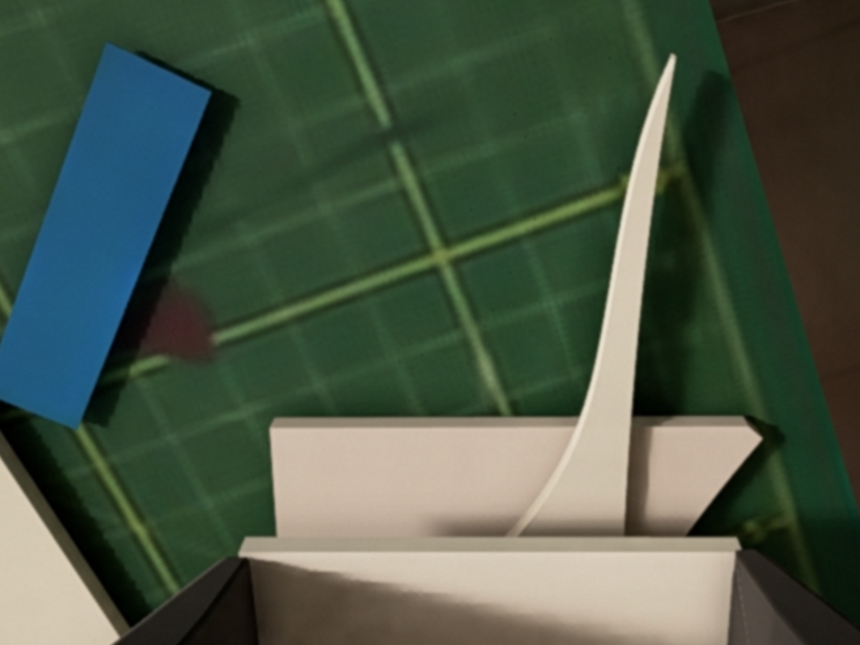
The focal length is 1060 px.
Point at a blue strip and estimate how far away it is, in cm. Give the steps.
Pixel: (145, 155)
Endpoints: (44, 217), (146, 257)
Size in pixels = √((146 − 44)² + (257 − 217)²) = 110 px
Actual size ≈ 1.2 cm
Distance = focal length × actual size ÷ size in pixels = 1060 × 1.2 ÷ 110 = 11.6 cm
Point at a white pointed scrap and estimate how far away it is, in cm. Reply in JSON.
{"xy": [559, 508], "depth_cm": 12.9}
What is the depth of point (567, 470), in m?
0.127
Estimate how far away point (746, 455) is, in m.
0.131
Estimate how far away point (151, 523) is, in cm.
13.6
